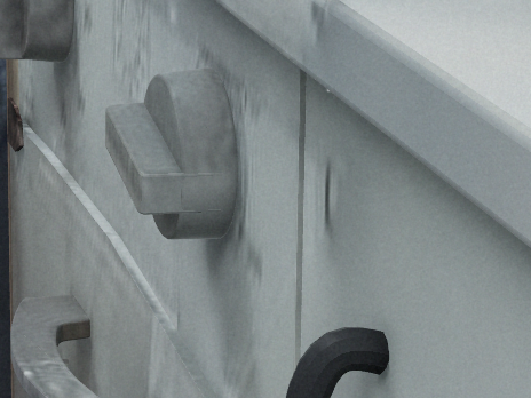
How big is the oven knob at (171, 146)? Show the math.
Actual span ≈ 4.0 cm
Edge pixels: (163, 73), (181, 238)
Span in the image = √((181 − 163)² + (238 − 73)²) = 166 px
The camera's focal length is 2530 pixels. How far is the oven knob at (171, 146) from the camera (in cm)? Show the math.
Depth = focal length × actual span ÷ span in the image = 2530 × 4.0 ÷ 166 = 61.0 cm
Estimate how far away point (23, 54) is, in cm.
77.4
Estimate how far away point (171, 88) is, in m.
0.601
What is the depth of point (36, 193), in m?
0.826
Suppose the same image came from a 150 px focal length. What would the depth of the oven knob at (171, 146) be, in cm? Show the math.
Depth = focal length × actual span ÷ span in the image = 150 × 4.0 ÷ 166 = 3.6 cm
